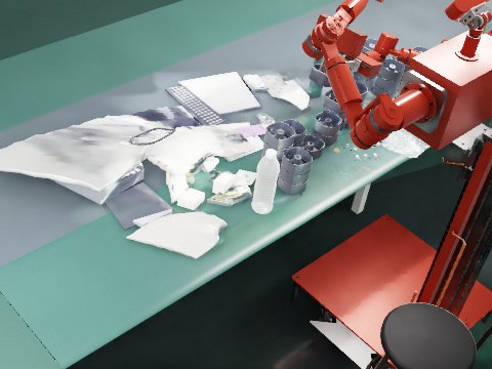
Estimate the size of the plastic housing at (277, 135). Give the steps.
True size ≈ 9.2 cm
Endpoints: (265, 135), (295, 135)
Size in the image = 295 - 265 = 30 px
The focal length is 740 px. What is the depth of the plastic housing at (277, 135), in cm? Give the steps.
Depth = focal length · true size / size in the image = 740 · 9.2 / 30 = 226.9 cm
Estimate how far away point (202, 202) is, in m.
2.289
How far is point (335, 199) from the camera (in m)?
2.365
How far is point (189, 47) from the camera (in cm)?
295.1
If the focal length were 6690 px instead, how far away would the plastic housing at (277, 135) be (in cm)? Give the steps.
Depth = focal length · true size / size in the image = 6690 · 9.2 / 30 = 2051.6 cm
